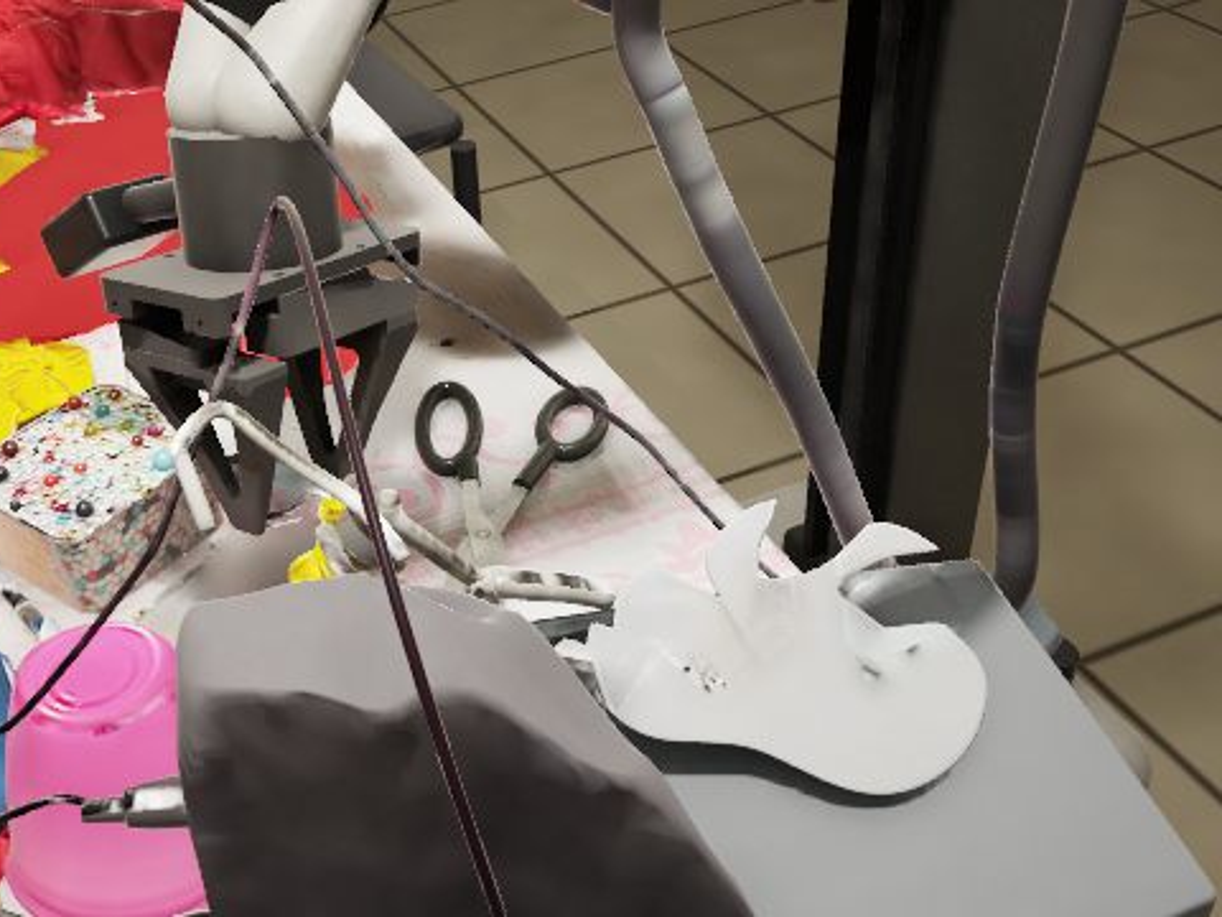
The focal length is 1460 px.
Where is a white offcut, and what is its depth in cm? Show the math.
Location: (897, 694)
Endpoints: (622, 591), (987, 688)
Span in the image = √((987 − 622)² + (688 − 591)²) = 378 px
Actual span ≈ 9.1 cm
Distance from the camera = focal length × actual span ÷ span in the image = 1460 × 9.1 ÷ 378 = 35.1 cm
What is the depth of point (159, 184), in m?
0.542
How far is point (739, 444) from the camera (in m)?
1.948
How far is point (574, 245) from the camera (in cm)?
240.7
